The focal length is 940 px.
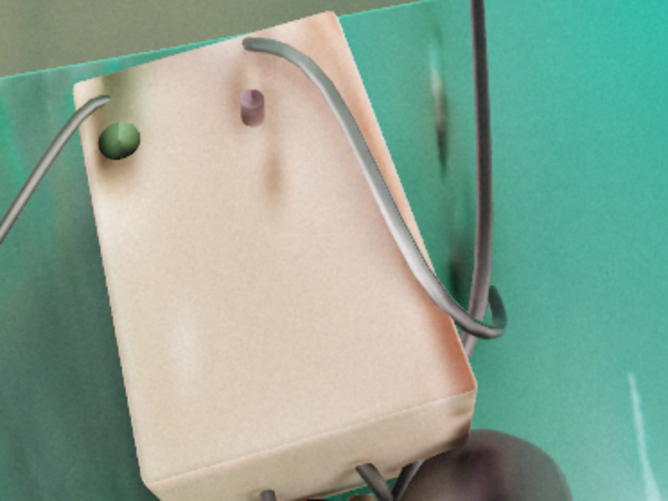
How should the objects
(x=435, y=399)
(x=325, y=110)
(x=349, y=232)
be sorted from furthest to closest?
(x=325, y=110), (x=349, y=232), (x=435, y=399)

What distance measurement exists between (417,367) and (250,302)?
5.1 cm

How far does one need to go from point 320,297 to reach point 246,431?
0.044 m

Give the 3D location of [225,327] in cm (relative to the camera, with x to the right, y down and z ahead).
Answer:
(-3.1, 2.2, 26.8)

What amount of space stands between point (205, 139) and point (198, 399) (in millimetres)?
87

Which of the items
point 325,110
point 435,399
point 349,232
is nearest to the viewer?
point 435,399

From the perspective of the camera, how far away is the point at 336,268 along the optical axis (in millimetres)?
274

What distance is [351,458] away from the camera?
0.911 feet

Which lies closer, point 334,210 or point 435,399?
point 435,399

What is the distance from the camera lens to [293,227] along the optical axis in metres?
0.281

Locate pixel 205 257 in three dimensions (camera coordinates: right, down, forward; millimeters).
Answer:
(-38, 2, 279)

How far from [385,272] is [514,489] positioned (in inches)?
3.08

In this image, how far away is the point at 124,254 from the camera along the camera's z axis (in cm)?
28.2

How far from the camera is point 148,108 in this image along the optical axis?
0.306 metres

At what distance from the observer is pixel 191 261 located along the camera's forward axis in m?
0.279

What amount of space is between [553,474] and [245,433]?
102 mm

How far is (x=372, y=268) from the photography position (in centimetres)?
27.3

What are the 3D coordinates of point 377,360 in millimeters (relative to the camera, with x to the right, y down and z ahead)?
(12, 30, 260)

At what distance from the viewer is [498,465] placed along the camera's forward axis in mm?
292

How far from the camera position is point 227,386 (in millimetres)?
260

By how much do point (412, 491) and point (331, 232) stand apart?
85 millimetres

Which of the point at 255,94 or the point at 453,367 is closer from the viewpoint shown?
the point at 453,367
